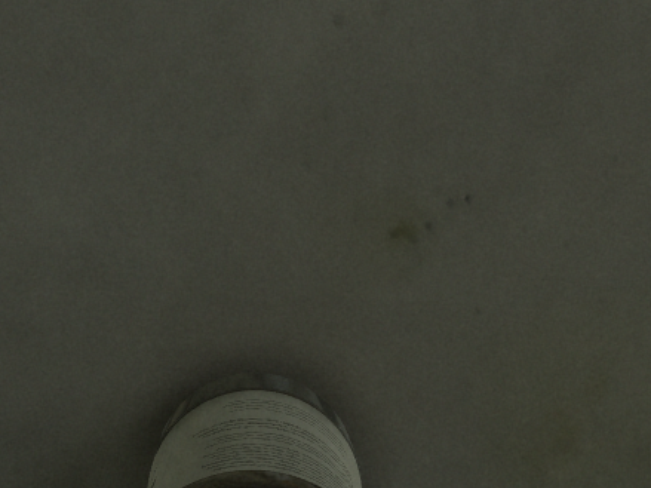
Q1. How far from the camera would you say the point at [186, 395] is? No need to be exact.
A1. 23 centimeters

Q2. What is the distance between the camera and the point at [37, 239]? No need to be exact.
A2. 23 centimeters

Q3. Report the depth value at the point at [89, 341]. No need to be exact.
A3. 23 centimeters

